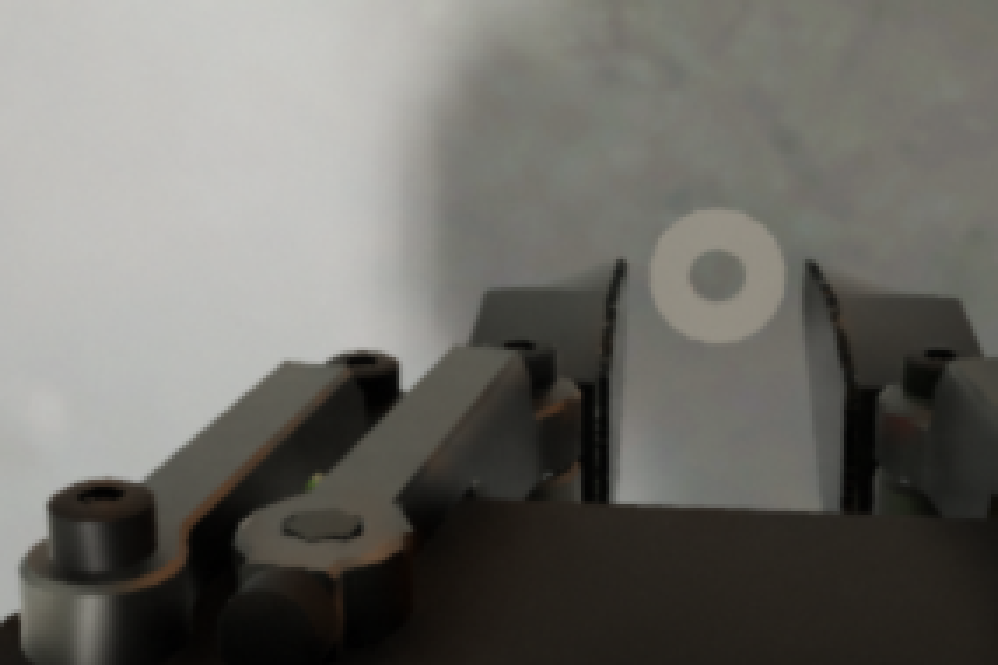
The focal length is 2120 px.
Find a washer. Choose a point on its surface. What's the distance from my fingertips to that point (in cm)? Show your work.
Where the fingertips would meet: at (715, 286), depth ≈ 24.1 cm
Washer: at (765, 257), depth ≈ 24.7 cm
Ahead = object depth - fingertip depth = 24.7 - 24.1 = 0.6 cm
Right of the fingertips ≈ 0.6 cm
Down from the fingertips ≈ -0.3 cm
Straight-line distance = √(ahead² + right² + down²) = √(0.6² + 0.6² + (-0.3)²) = 0.9 cm
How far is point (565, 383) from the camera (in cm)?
17.6
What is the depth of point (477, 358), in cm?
16.1
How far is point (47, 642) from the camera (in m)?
0.123
